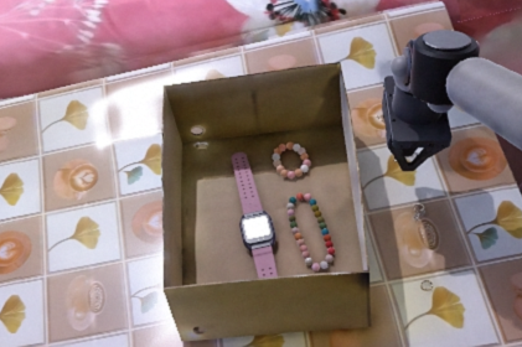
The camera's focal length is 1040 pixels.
Question: how wide would u say the orange pink bead bracelet at column 303, row 154 is
Give it in cm. Round it.
Answer: 4

Question: Tell me how wide the multicolour bead bracelet at column 320, row 218 is. Give it in cm. Round it.
Answer: 4

Question: So how far away from us is the pink strap watch at column 258, row 219 in this picture (cm)? Round it.
Answer: 129

Question: Hey, how wide's the brown cardboard box at column 225, row 296 (cm)? Round it.
Answer: 24

Question: distance from the pink strap watch at column 258, row 219 to the multicolour bead bracelet at column 320, row 218 (cm)? Round it.
Answer: 8

Question: Between the orange pink bead bracelet at column 303, row 154 and the brown cardboard box at column 225, row 296, which is further from where the shot was taken?
Answer: orange pink bead bracelet

